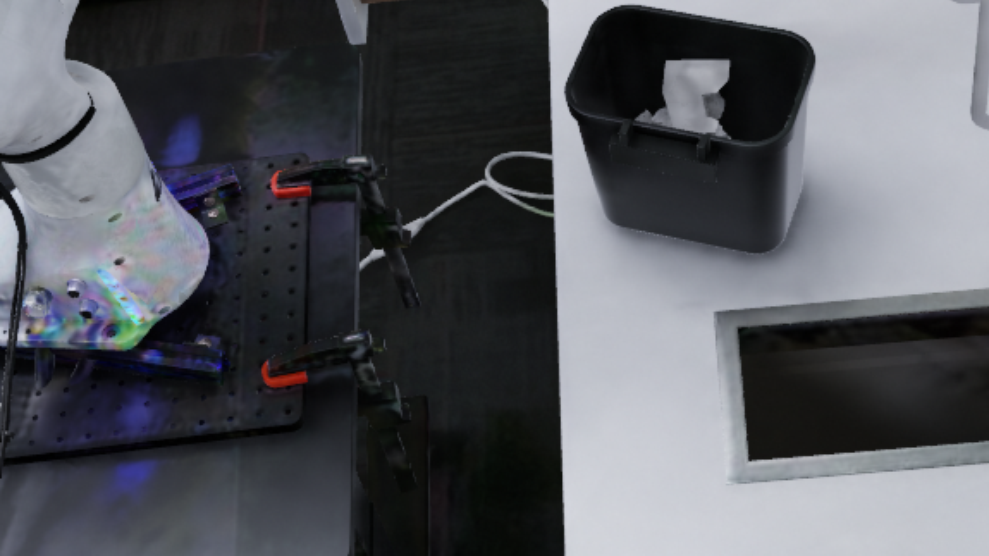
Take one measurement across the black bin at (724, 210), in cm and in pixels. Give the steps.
Real size: about 20.2 cm
Opposite edges: (567, 107), (804, 148)
Apparent size = sqrt((804 - 567)^2 + (148 - 107)^2) = 241 px
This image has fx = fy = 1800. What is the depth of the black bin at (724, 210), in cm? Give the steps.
Depth = focal length * real size / apparent size = 1800 * 20.2 / 241 = 150.9 cm
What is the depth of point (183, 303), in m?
1.65
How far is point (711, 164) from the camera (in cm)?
141.5
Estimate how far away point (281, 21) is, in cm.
300.6
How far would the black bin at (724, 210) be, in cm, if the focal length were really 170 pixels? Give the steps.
Depth = focal length * real size / apparent size = 170 * 20.2 / 241 = 14.2 cm
